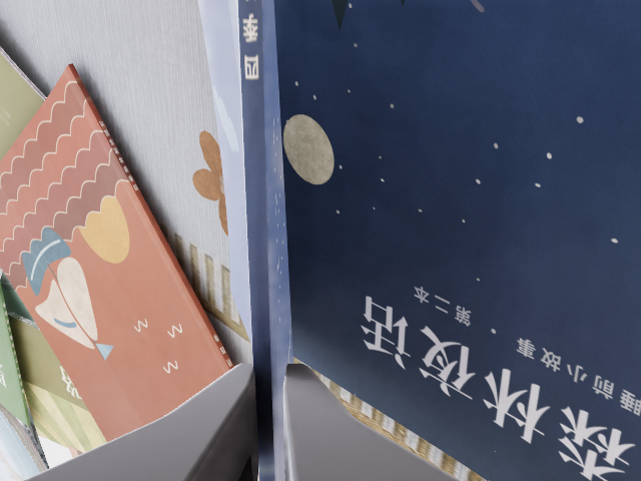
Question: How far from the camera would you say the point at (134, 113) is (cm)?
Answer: About 33.6 cm.

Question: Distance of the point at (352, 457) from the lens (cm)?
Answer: About 7.3 cm.

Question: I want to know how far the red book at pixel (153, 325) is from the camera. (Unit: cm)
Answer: About 38.3 cm.

